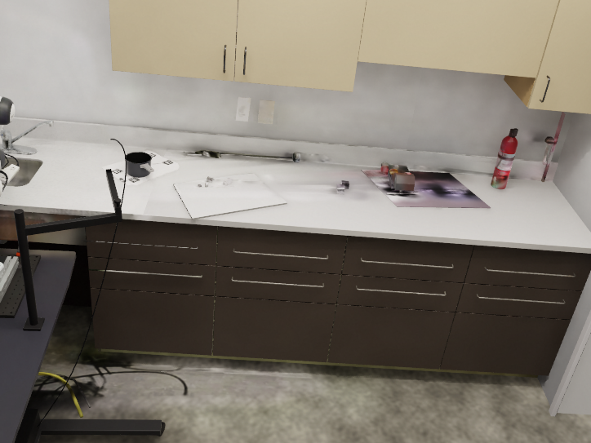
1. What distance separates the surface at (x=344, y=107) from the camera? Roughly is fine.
3.1 meters.
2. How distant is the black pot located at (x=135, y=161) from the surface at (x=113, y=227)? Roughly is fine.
0.4 meters.
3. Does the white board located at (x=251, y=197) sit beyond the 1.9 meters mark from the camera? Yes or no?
Yes.
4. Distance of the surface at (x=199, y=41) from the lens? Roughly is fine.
2.6 meters.
